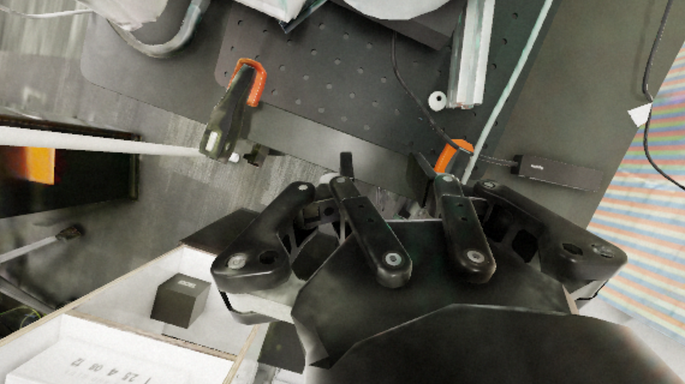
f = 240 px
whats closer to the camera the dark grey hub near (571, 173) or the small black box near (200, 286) the dark grey hub
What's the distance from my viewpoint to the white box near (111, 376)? 14.7 inches
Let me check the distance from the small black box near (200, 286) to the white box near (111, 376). 12.3 inches
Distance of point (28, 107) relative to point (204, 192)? 33.6 inches
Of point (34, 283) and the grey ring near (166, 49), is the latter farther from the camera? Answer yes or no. no
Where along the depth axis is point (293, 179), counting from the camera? 46.1 inches
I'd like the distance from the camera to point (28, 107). 45.3 inches
